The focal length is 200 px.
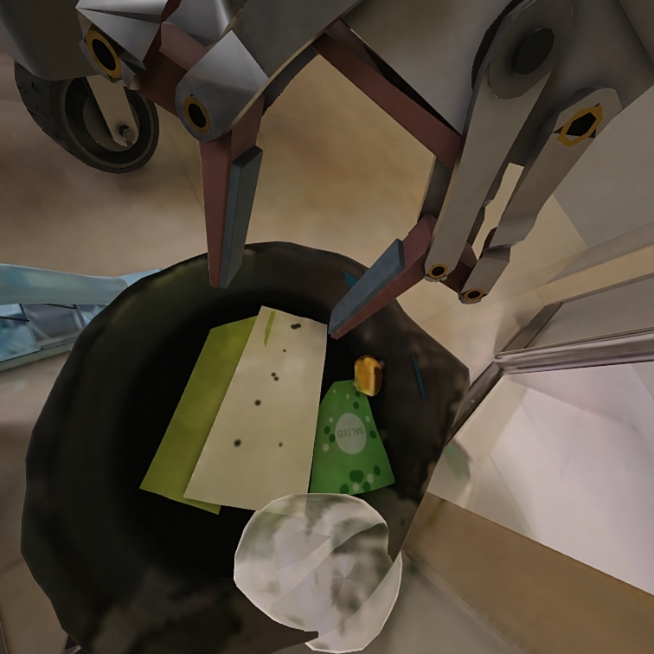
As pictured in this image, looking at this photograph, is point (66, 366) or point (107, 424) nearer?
point (66, 366)

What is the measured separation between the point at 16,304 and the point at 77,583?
0.373 m

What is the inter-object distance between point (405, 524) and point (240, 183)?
0.773ft

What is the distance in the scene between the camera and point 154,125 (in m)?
0.388

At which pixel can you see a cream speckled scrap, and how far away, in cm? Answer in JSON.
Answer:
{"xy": [257, 463], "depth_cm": 14.9}

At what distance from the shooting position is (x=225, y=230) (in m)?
0.078

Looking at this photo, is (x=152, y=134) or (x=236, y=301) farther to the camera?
(x=152, y=134)

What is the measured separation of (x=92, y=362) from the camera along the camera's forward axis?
11.8cm

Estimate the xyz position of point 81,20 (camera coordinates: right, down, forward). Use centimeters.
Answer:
(-4.8, -6.0, 4.1)

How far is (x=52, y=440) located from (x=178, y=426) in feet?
0.181

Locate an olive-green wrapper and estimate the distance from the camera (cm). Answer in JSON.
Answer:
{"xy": [176, 450], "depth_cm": 13.7}

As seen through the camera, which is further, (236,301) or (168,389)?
(236,301)

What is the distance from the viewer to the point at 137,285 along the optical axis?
0.446 feet

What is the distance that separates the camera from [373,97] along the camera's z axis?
4.5cm

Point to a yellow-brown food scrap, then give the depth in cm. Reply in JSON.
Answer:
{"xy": [364, 379], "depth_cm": 23.4}

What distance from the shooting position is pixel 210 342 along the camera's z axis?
17.9cm

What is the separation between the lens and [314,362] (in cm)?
22.5

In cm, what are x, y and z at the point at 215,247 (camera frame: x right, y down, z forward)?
(-4.5, -3.2, 8.4)

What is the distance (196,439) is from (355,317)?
0.140 m

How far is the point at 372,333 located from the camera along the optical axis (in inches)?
9.90
